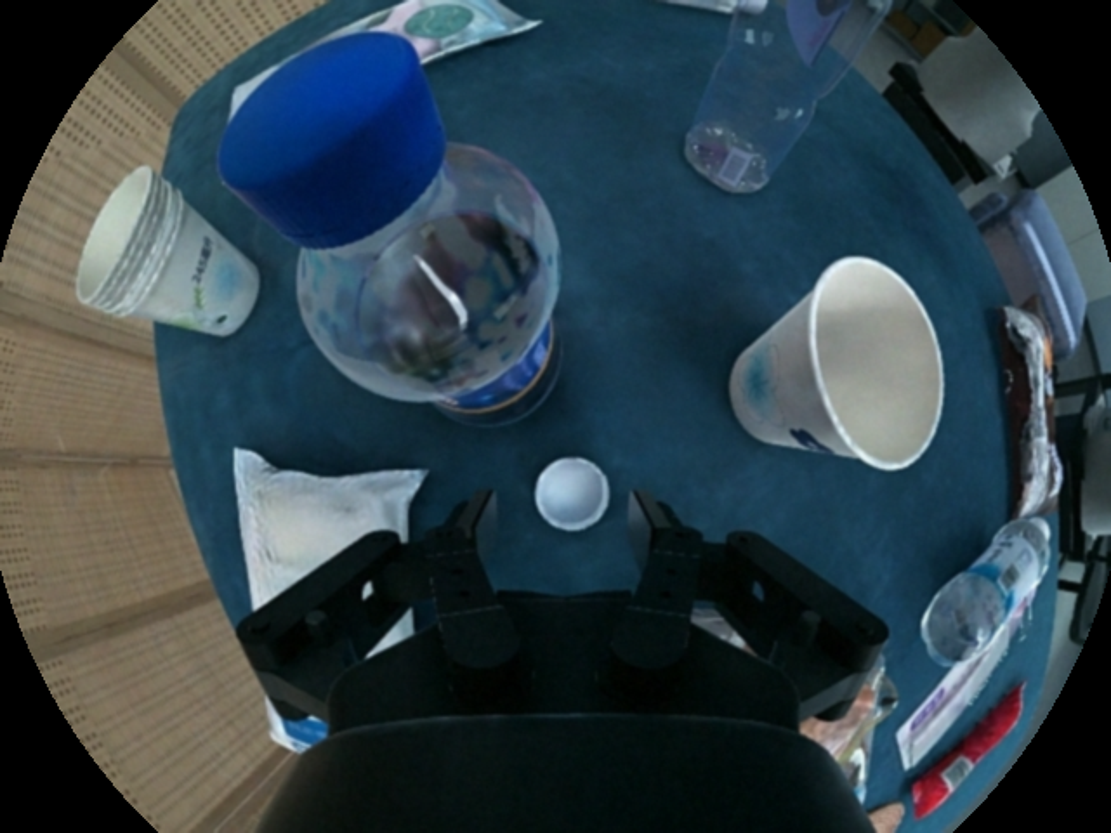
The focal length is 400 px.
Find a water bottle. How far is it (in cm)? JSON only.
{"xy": [957, 601], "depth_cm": 13.5}
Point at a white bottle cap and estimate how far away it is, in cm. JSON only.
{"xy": [559, 485], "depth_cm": 17.8}
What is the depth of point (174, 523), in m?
0.80
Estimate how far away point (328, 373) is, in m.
0.18
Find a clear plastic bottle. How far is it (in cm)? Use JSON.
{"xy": [752, 125], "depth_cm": 13.7}
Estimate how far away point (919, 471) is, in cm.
17.7
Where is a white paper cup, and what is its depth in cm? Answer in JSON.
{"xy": [880, 406], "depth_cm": 13.0}
